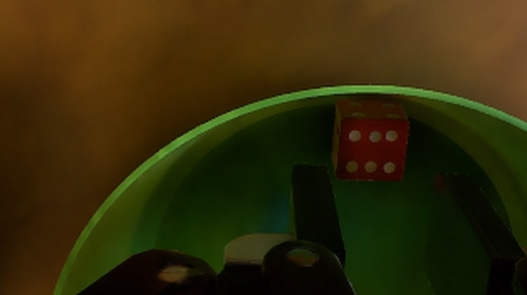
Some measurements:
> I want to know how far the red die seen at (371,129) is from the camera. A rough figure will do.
Roughly 18 centimeters from the viewpoint.
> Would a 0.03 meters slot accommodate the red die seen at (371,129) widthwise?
Yep
